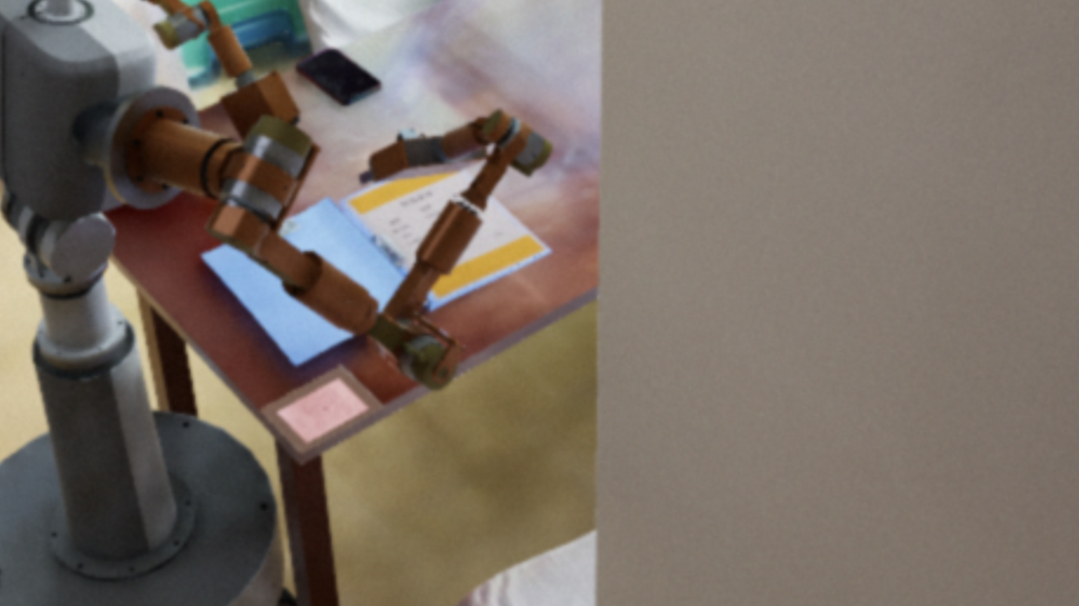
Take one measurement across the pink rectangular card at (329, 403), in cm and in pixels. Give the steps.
True size ≈ 14.3 cm
Endpoints: (280, 432), (361, 386)
Size in the image = √((361 - 280)² + (432 - 386)²) = 93 px
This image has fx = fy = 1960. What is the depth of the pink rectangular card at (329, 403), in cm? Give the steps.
Distance = focal length · true size / size in the image = 1960 · 14.3 / 93 = 301.4 cm
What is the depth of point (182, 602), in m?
3.17
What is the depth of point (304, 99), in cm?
350.3
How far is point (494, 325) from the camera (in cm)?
302.6
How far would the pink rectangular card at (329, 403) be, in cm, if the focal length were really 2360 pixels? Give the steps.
Distance = focal length · true size / size in the image = 2360 · 14.3 / 93 = 362.9 cm
